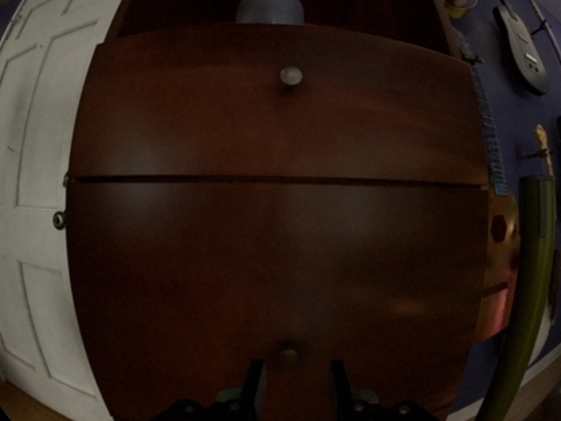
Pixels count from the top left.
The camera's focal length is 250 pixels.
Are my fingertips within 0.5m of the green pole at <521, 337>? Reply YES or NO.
YES
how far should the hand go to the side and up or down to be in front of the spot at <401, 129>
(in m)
right by 0.076m; up by 0.153m
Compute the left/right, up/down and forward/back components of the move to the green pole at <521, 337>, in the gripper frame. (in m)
right by 0.357m; down by 0.119m; forward by 0.126m
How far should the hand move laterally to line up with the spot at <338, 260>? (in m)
right by 0.027m
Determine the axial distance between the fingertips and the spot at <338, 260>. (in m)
0.035m
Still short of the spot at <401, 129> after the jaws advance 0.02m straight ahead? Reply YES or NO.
YES
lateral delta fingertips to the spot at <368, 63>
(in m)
right by 0.055m
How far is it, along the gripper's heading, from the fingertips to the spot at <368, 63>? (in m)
0.041m
